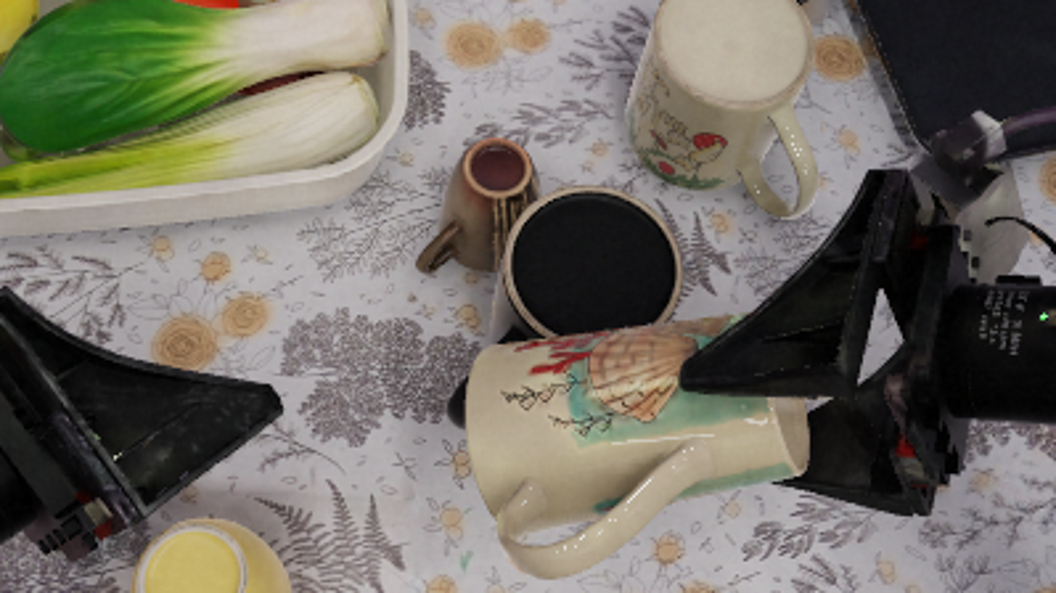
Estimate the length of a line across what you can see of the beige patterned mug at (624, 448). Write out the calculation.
Actual size: about 15.5 cm
Endpoints: (474, 469), (806, 424)
Apparent size = sqrt((806 - 474)^2 + (469 - 424)^2) = 335 px
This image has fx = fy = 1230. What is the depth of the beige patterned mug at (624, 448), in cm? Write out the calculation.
Depth = focal length * actual size / apparent size = 1230 * 15.5 / 335 = 56.9 cm
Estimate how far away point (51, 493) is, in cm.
45.0
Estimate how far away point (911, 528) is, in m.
0.761
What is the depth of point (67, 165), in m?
0.769
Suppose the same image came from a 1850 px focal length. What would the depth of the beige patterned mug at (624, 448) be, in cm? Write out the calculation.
Depth = focal length * actual size / apparent size = 1850 * 15.5 / 335 = 85.6 cm
